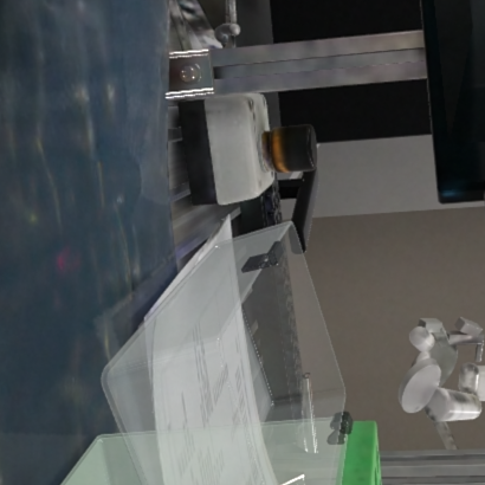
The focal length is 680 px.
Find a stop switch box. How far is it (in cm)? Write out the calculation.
Position in the image: (228, 174)
Edges: (184, 155), (315, 136)
Apparent size = sqrt((315 - 184)^2 + (155 - 136)^2) = 132 px
Physical size: about 9.6 cm
Depth = focal length * physical size / apparent size = 680 * 9.6 / 132 = 49.5 cm
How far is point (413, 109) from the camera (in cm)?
152.3
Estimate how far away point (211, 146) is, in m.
0.48
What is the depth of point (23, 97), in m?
0.29
